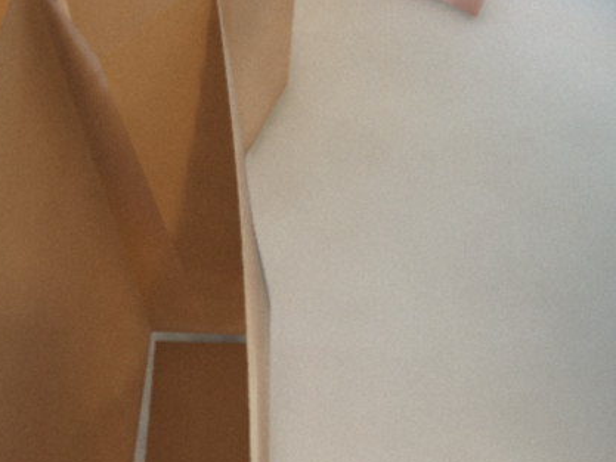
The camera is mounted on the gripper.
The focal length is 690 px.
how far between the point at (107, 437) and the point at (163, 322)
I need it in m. ~0.102 metres.
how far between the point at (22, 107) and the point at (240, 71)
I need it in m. ~0.242 metres.
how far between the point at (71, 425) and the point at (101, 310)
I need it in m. ~0.048 metres.
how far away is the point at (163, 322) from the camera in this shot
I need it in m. ~0.372 metres.
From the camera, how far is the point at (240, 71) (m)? ~0.392 metres.
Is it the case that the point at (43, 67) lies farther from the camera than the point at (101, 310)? No.
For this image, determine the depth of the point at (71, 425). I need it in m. ~0.215 metres.
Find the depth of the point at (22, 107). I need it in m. ~0.159 metres.
